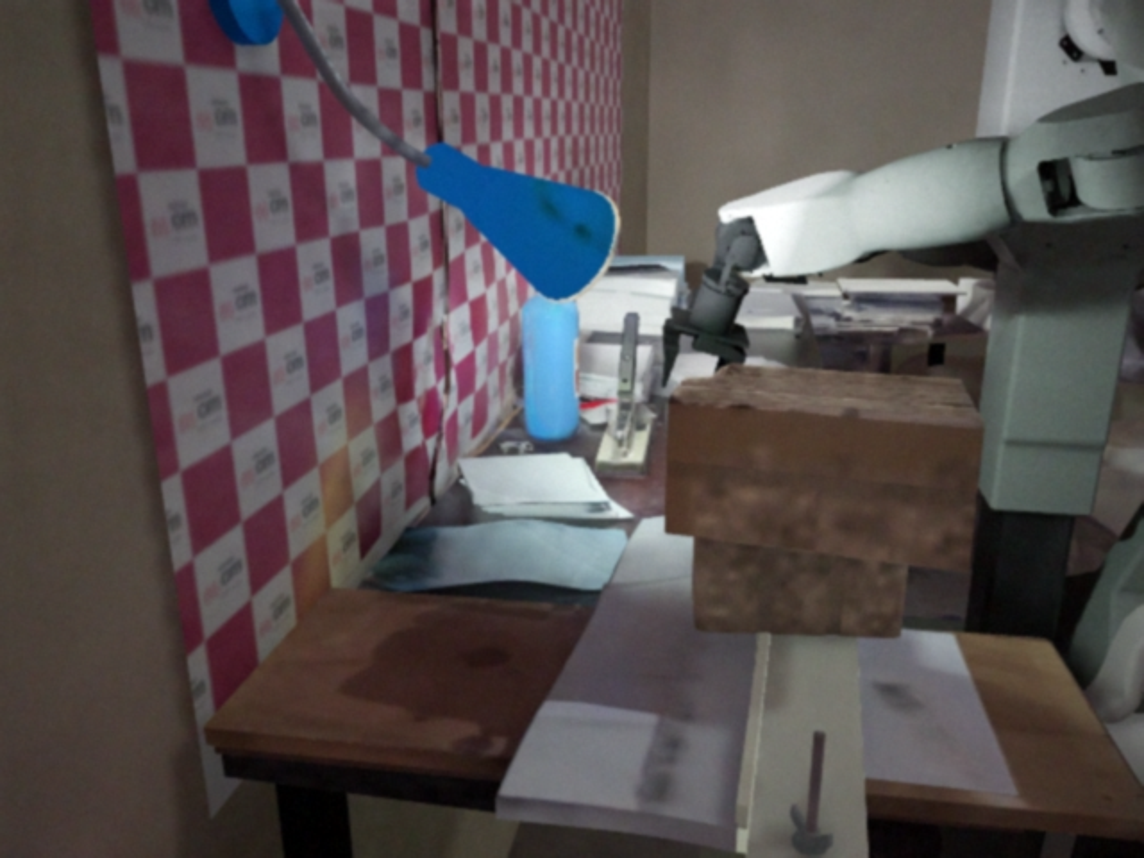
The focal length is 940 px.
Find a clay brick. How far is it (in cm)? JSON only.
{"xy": [887, 483], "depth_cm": 56.1}
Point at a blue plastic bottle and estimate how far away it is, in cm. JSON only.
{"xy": [547, 408], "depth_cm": 130.1}
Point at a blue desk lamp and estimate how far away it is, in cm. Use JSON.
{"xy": [571, 224], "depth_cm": 87.1}
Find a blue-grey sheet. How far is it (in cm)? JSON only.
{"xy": [462, 547], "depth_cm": 97.4}
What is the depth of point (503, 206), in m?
0.839
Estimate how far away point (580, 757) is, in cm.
56.3
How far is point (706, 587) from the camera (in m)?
0.664
